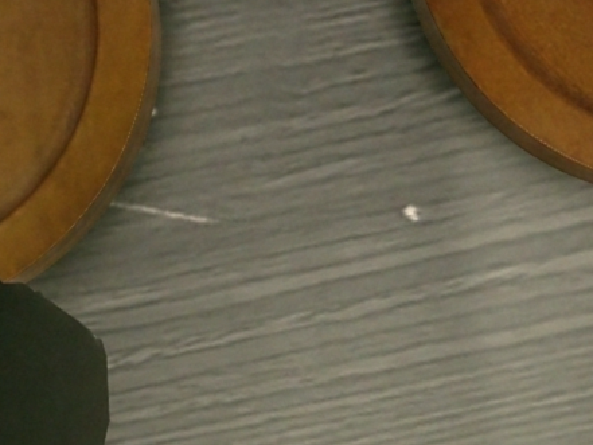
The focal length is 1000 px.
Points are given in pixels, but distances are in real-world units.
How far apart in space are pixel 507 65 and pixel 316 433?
0.08 metres

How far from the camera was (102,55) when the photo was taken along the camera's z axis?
188 millimetres

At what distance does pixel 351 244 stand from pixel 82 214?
5.2 cm

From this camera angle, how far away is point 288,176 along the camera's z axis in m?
0.20

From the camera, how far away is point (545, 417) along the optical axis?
0.20m

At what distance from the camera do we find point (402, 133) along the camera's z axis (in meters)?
0.20

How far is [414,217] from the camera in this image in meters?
0.20

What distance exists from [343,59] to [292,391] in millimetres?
67

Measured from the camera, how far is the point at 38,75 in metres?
0.19

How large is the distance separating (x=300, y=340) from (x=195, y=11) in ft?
0.23

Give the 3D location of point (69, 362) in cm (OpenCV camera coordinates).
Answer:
(-2.1, 1.3, 9.4)

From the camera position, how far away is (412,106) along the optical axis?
0.20m

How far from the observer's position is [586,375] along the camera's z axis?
0.20m

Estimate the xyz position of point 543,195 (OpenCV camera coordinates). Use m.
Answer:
(0.049, -0.005, 0.198)

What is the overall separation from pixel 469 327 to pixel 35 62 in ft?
0.32

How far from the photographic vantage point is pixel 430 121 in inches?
7.86

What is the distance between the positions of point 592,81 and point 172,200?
84 mm

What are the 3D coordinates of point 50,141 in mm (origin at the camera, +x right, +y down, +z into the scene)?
(-47, -15, 190)
